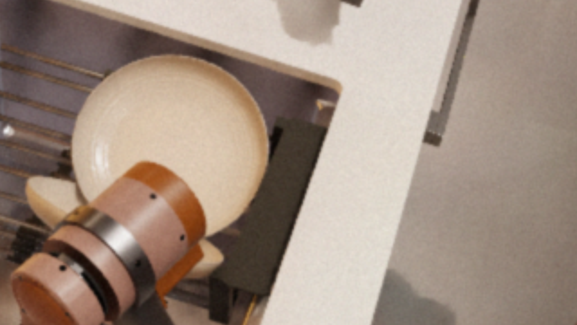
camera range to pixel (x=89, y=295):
2.0 feet.
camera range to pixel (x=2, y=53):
4.4 feet.
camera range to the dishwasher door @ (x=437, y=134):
4.5 feet.
